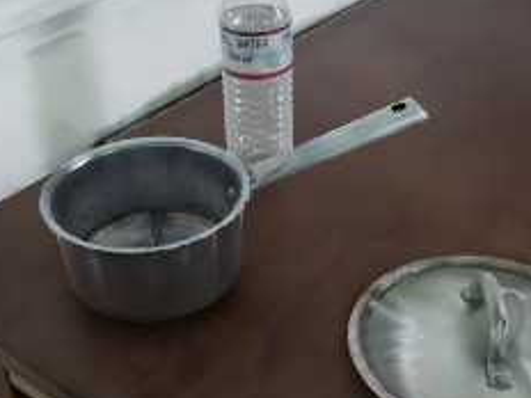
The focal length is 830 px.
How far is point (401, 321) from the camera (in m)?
0.61
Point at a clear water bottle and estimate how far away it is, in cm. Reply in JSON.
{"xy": [255, 126], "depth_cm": 75.4}
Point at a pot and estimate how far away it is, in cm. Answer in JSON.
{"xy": [94, 207], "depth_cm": 68.1}
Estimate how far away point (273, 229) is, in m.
0.72
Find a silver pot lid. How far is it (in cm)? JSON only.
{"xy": [500, 389], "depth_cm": 55.0}
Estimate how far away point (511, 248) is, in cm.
69.0
